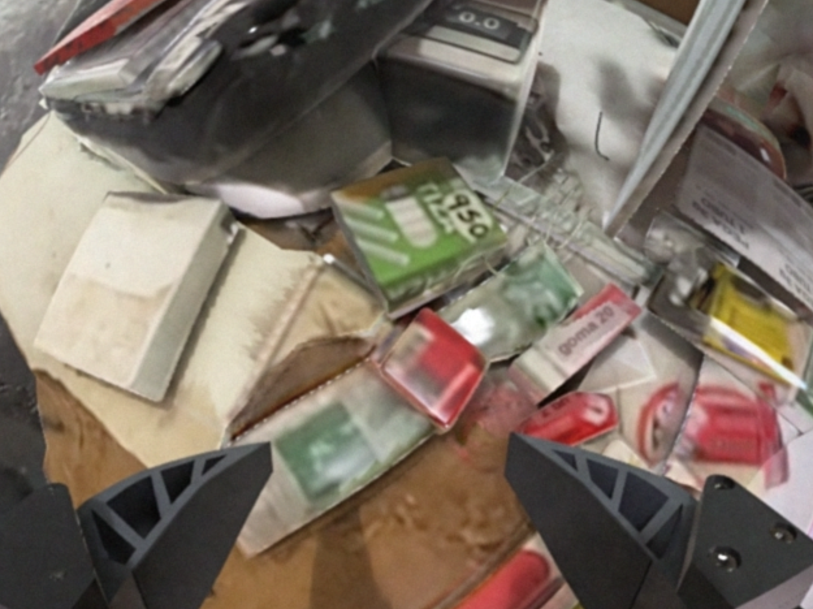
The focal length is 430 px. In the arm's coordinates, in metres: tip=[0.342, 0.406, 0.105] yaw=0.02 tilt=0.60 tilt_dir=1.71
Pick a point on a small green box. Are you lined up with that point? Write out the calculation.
Small green box: pixel (423, 233)
Going straight down, the gripper lands at: (396, 470)
Error right in the picture ≈ 0.016 m
Error up in the picture ≈ 0.107 m
Picture right, in the arm's axes = (cos(yaw), sin(yaw)) = (cos(0.02), sin(0.02)) = (1.000, 0.020)
Picture up, in the arm's axes = (-sin(yaw), cos(yaw)) = (-0.020, 1.000)
Move = error right * picture right + error up * picture up = 0.016 * (1.000, 0.020) + 0.107 * (-0.020, 1.000) = (0.014, 0.107) m
New position = tip + move = (0.342, 0.406) + (0.014, 0.107) = (0.356, 0.513) m
Distance to move = sqrt(0.014^2 + 0.107^2) = 0.108 m
Lined up (within 0.02 m)? 0.108 >= 0.02, so no
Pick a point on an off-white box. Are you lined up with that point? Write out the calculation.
Off-white box: pixel (132, 296)
Going straight down, the gripper lands at: (396, 470)
Error right in the picture ≈ -0.126 m
Error up in the picture ≈ 0.074 m
Picture right, in the arm's axes = (cos(yaw), sin(yaw)) = (cos(0.02), sin(0.02)) = (1.000, 0.020)
Picture up, in the arm's axes = (-sin(yaw), cos(yaw)) = (-0.020, 1.000)
Move = error right * picture right + error up * picture up = -0.126 * (1.000, 0.020) + 0.074 * (-0.020, 1.000) = (-0.127, 0.071) m
New position = tip + move = (0.342, 0.406) + (-0.127, 0.071) = (0.215, 0.477) m
Distance to move = sqrt((-0.127)^2 + 0.071^2) = 0.145 m
Lined up (within 0.02 m)? 0.145 >= 0.02, so no
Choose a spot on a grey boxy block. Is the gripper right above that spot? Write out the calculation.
Grey boxy block: pixel (439, 100)
Going straight down, the gripper lands at: (396, 470)
Error right in the picture ≈ 0.027 m
Error up in the picture ≈ 0.160 m
Picture right, in the arm's axes = (cos(yaw), sin(yaw)) = (cos(0.02), sin(0.02)) = (1.000, 0.020)
Picture up, in the arm's axes = (-sin(yaw), cos(yaw)) = (-0.020, 1.000)
Move = error right * picture right + error up * picture up = 0.027 * (1.000, 0.020) + 0.160 * (-0.020, 1.000) = (0.024, 0.161) m
New position = tip + move = (0.342, 0.406) + (0.024, 0.161) = (0.366, 0.567) m
Distance to move = sqrt(0.024^2 + 0.161^2) = 0.163 m
Lined up (within 0.02 m)? 0.163 >= 0.02, so no
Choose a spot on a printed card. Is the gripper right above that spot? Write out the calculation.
Printed card: pixel (756, 216)
Going straight down, the gripper lands at: (396, 470)
Error right in the picture ≈ 0.215 m
Error up in the picture ≈ 0.109 m
Picture right, in the arm's axes = (cos(yaw), sin(yaw)) = (cos(0.02), sin(0.02)) = (1.000, 0.020)
Picture up, in the arm's axes = (-sin(yaw), cos(yaw)) = (-0.020, 1.000)
Move = error right * picture right + error up * picture up = 0.215 * (1.000, 0.020) + 0.109 * (-0.020, 1.000) = (0.213, 0.113) m
New position = tip + move = (0.342, 0.406) + (0.213, 0.113) = (0.555, 0.519) m
Distance to move = sqrt(0.213^2 + 0.113^2) = 0.241 m
Lined up (within 0.02 m)? 0.241 >= 0.02, so no
